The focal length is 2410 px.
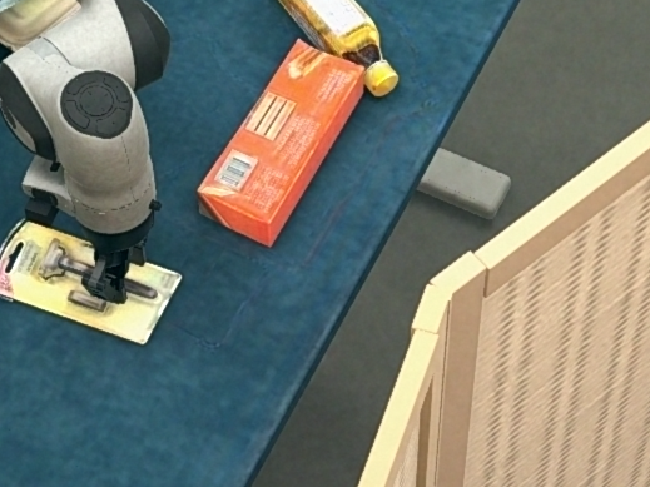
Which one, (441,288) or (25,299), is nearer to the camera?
(441,288)

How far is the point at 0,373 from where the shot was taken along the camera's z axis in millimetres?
2563

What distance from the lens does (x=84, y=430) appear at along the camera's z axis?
252.8 centimetres

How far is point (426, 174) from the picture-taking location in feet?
11.569

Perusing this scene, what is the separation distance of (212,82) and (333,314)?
0.333 meters

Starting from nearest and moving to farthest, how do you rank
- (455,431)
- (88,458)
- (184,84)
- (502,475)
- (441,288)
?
1. (441,288)
2. (455,431)
3. (502,475)
4. (88,458)
5. (184,84)

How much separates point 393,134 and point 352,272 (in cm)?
18.3

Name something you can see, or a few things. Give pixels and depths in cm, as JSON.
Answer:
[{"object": "razor", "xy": [54, 279], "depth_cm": 261.4}, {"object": "orange red box", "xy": [322, 95], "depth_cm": 267.4}]

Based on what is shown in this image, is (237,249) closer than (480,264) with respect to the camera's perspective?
No

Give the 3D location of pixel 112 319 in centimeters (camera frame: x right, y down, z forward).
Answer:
(-22.8, 8.2, 258.9)

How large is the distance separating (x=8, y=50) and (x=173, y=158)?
0.802 ft

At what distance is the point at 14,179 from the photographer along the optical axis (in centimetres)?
268.5

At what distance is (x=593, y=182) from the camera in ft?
4.964

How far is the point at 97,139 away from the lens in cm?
228.3

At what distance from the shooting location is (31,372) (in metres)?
2.563

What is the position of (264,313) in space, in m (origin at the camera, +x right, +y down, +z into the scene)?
(-0.065, 0.075, 2.595)

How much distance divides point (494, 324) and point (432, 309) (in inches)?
4.94

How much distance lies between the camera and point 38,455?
251.4 cm
